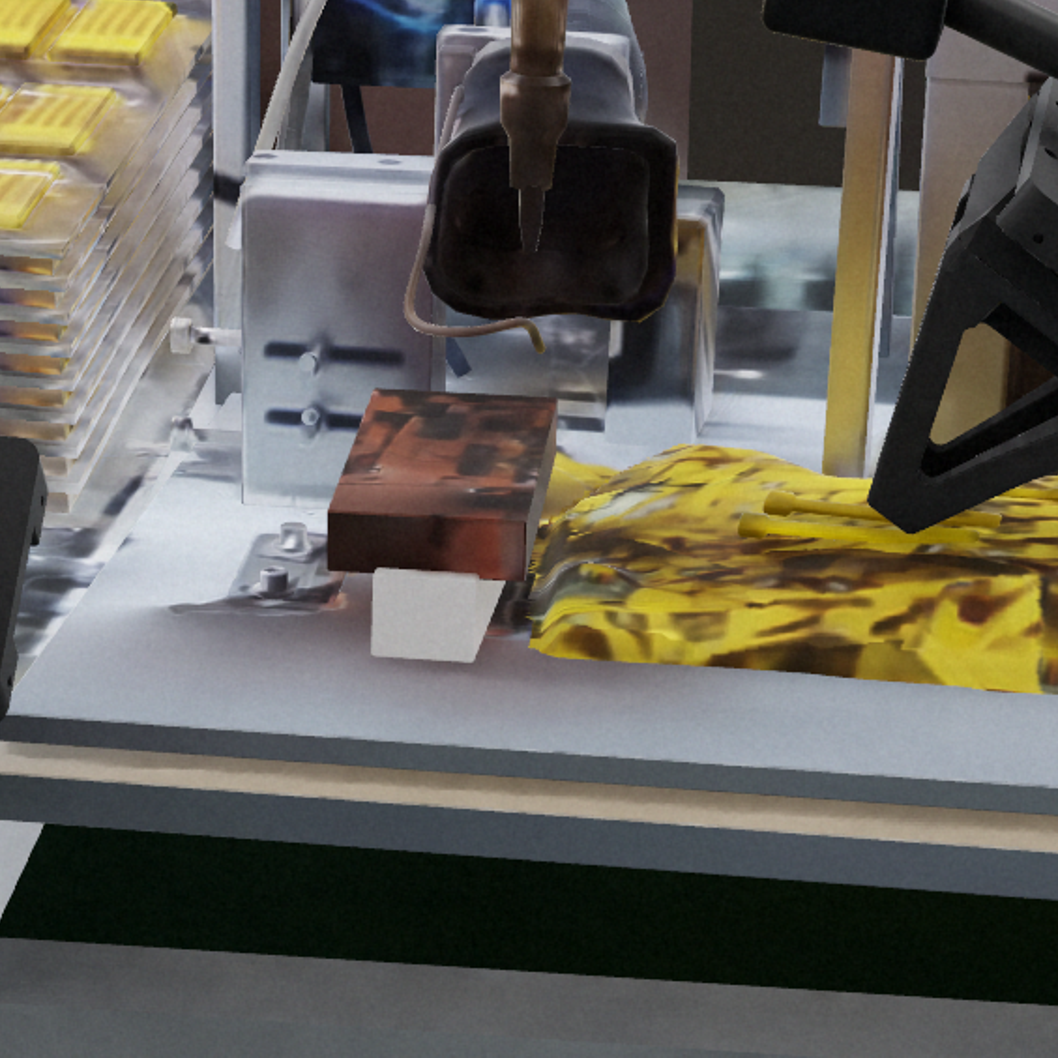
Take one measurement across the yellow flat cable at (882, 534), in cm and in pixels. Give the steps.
Physical size ≈ 5.9 cm
Opposite edges: (739, 524), (975, 542)
Size in the image = √((975 - 739)² + (542 - 524)²) = 237 px
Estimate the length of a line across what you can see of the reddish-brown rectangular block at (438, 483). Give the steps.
Physical size ≈ 5.3 cm
Opposite edges: (339, 478), (546, 490)
Size in the image = √((546 - 339)² + (490 - 478)²) = 207 px
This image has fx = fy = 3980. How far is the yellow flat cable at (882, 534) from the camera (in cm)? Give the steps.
Depth = focal length · physical size / size in the image = 3980 · 5.9 / 237 = 99.1 cm
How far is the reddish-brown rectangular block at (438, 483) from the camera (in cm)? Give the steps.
Depth = focal length · physical size / size in the image = 3980 · 5.3 / 207 = 101.9 cm
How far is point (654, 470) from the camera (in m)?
1.079
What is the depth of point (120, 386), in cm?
116.8
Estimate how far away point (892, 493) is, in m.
0.983
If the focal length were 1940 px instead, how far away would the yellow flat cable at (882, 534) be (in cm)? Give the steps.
Depth = focal length · physical size / size in the image = 1940 · 5.9 / 237 = 48.3 cm
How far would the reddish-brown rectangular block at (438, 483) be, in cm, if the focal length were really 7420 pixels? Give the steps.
Depth = focal length · physical size / size in the image = 7420 · 5.3 / 207 = 190.0 cm
